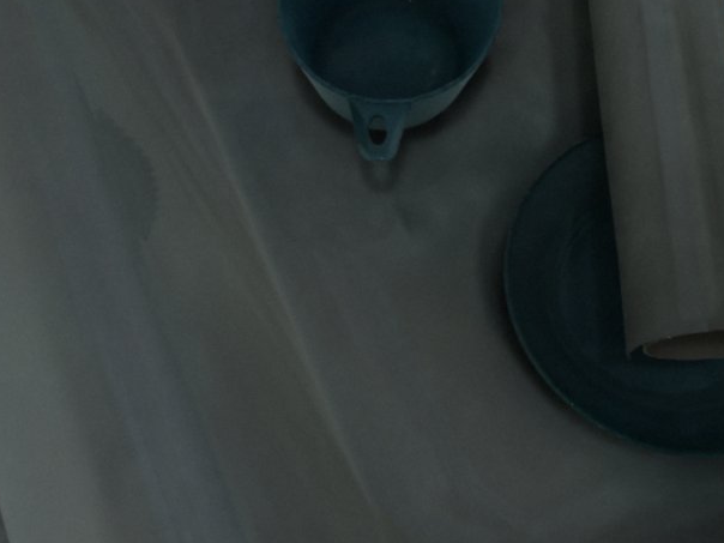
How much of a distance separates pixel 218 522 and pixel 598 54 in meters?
0.26

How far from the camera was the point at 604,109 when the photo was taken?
294 mm

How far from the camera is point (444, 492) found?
29.1 cm

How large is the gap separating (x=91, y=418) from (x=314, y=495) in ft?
0.27

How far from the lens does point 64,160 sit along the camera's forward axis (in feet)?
0.48

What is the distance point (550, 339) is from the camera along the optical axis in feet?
0.99

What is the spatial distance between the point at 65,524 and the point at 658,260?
20.5cm

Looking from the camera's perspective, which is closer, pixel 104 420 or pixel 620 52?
pixel 104 420

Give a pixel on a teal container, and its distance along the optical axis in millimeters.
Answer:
[357,53], 350 millimeters

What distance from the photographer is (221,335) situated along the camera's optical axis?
0.584 feet

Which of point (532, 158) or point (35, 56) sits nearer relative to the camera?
point (35, 56)

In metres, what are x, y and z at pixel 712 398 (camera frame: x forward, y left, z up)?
(0.296, -0.147, -0.053)

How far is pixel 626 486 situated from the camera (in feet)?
0.95

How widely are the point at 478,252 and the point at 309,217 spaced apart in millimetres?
79

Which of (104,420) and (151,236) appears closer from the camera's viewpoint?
(104,420)

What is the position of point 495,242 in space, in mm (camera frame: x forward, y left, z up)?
(324, -61, 13)

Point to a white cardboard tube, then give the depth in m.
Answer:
(652, 156), 0.259 m

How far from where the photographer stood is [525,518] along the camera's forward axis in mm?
288

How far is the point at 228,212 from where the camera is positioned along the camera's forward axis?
251 mm
